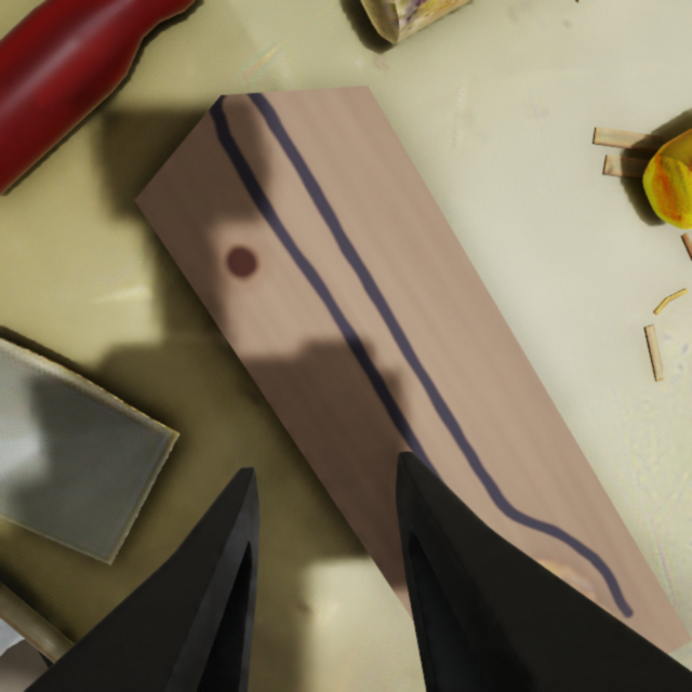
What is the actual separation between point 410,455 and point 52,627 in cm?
14.6

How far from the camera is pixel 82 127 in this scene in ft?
0.497

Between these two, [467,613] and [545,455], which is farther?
[545,455]

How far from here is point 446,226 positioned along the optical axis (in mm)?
144

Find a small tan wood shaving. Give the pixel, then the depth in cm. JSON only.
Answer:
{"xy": [615, 164], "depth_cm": 15.8}

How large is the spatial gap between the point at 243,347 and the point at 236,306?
1.2 cm

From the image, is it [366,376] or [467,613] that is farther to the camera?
[366,376]

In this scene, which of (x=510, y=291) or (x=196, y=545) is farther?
(x=510, y=291)

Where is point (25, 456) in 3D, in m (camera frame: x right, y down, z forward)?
(-0.099, 0.034, 0.153)

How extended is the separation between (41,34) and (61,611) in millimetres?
173

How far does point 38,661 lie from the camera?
90.3 centimetres

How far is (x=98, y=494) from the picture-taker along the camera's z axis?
0.156 m

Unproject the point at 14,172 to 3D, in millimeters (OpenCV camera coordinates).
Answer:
(-94, -49, 141)

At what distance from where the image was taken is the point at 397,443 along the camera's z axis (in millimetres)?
150

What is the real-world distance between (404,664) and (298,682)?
0.037m

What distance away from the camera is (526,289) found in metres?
0.163

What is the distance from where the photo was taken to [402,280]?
0.476 feet

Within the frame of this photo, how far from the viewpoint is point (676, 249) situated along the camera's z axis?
6.45 inches
